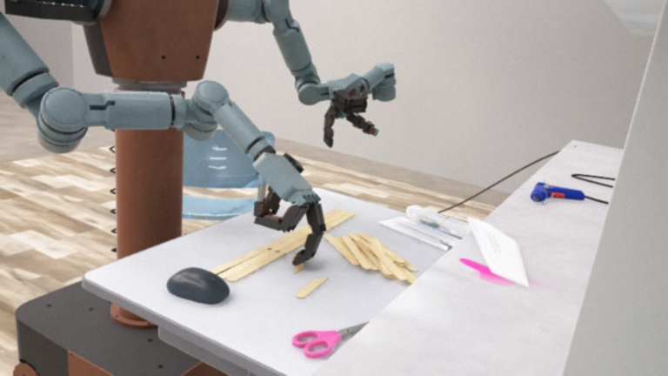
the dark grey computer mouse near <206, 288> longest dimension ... 9.5 centimeters
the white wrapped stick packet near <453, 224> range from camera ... 116.6 centimeters
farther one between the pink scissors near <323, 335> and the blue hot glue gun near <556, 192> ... the blue hot glue gun
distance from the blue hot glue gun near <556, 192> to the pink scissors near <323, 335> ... 70.0 centimeters
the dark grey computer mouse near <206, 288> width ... 5.4 centimeters
